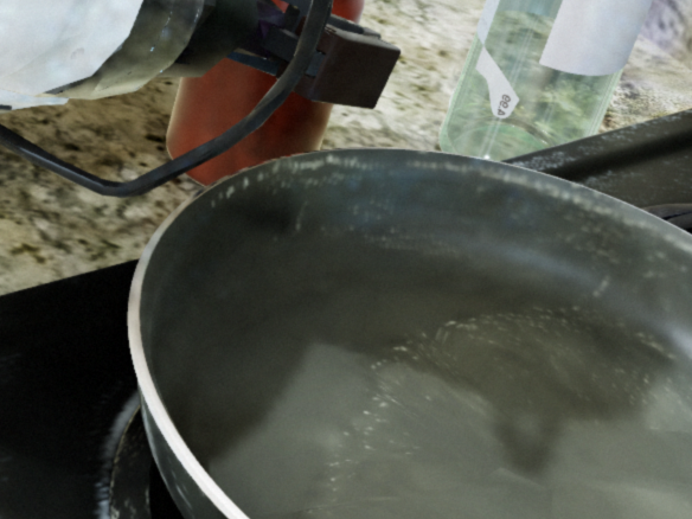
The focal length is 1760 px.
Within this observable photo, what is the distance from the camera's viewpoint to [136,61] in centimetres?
58.6

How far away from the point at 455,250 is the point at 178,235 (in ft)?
0.462

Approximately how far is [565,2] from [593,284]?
0.176 m

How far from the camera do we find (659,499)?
0.614 metres

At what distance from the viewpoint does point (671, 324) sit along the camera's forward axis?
69.1cm

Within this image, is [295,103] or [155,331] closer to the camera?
[155,331]

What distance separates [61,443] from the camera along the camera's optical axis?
576mm

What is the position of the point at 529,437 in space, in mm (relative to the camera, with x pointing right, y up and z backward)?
(64, -63, -623)

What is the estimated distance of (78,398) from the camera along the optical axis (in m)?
0.596

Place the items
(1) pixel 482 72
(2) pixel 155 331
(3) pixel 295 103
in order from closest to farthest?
(2) pixel 155 331, (3) pixel 295 103, (1) pixel 482 72

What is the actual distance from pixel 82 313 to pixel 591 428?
188 mm

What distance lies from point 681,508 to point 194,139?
301 mm

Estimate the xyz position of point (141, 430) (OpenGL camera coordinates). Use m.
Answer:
(-0.068, -0.057, -0.589)

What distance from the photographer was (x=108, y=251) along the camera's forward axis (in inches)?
29.69

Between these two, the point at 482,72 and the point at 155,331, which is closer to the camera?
the point at 155,331

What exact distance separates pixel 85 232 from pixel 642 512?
0.925ft

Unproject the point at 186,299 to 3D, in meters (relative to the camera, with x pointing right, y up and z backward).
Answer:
(-0.056, -0.014, -0.618)

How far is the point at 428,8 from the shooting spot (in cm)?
103.7

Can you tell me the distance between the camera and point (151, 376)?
1.734 feet

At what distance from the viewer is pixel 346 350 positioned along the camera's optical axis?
63.6cm

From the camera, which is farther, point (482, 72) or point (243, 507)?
point (482, 72)

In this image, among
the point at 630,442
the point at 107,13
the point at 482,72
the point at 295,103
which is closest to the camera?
the point at 107,13
